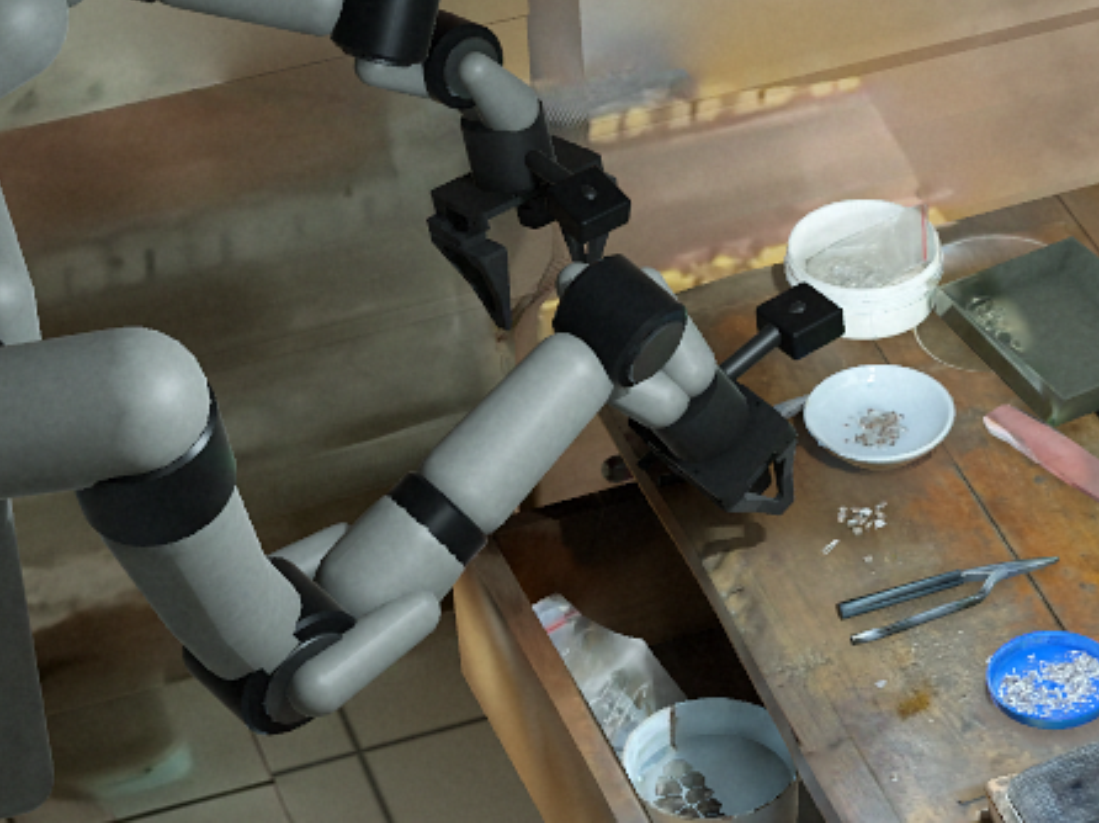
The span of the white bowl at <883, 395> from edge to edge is 0.1 m.
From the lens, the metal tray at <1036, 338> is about 3.2 m away.
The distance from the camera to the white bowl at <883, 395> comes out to 3.1 m.
